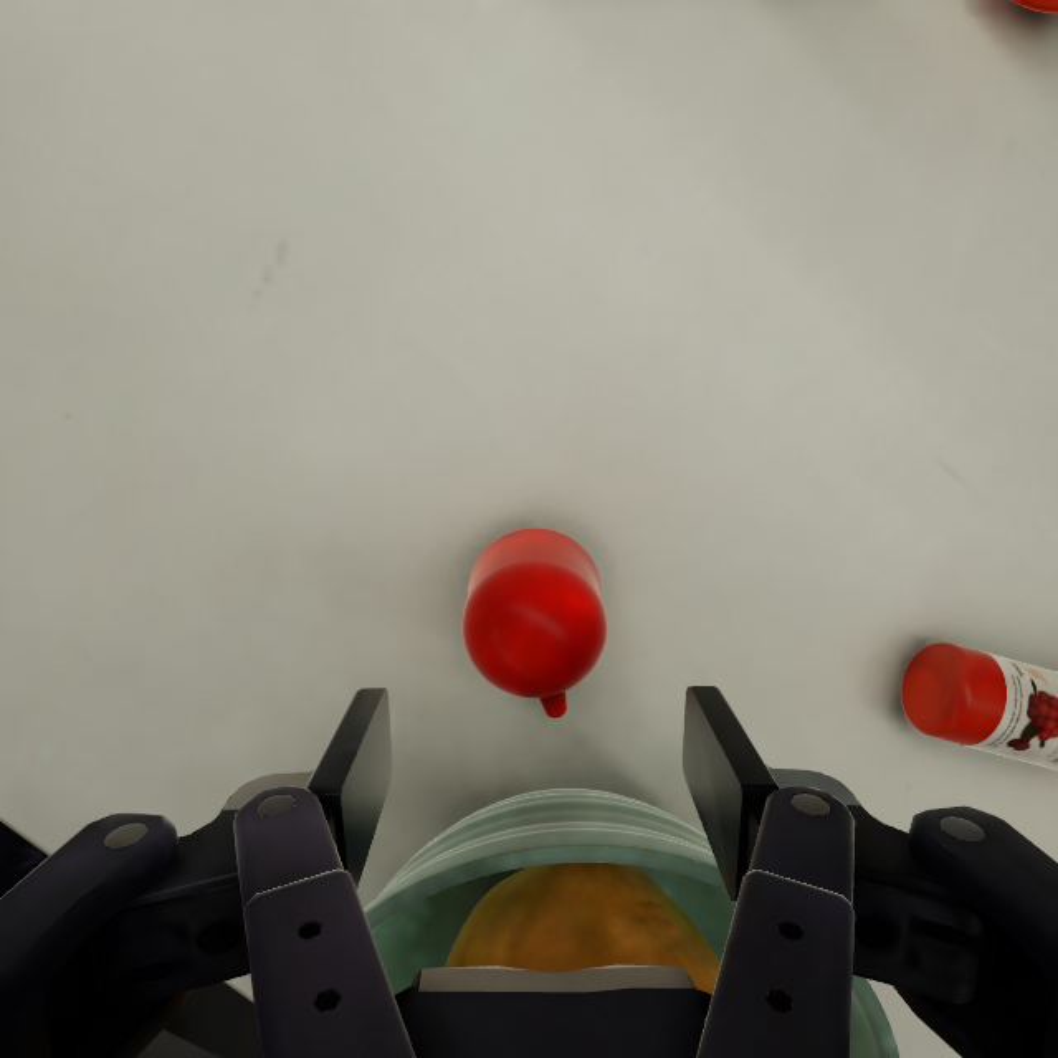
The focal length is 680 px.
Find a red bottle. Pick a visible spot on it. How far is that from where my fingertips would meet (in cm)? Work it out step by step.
Where the fingertips would meet: pixel (539, 724), depth ≈ 14.9 cm
Red bottle: pixel (1015, 711), depth ≈ 21.1 cm
Ahead = object depth - fingertip depth = 21.1 - 14.9 = 6.2 cm
Right of the fingertips ≈ 14.9 cm
Down from the fingertips ≈ 1.4 cm
Distance = √(ahead² + right² + down²) = √(6.2² + 14.9² + 1.4²) = 16.2 cm
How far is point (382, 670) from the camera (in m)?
0.24
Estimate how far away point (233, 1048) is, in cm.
121.8
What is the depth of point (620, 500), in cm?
22.8
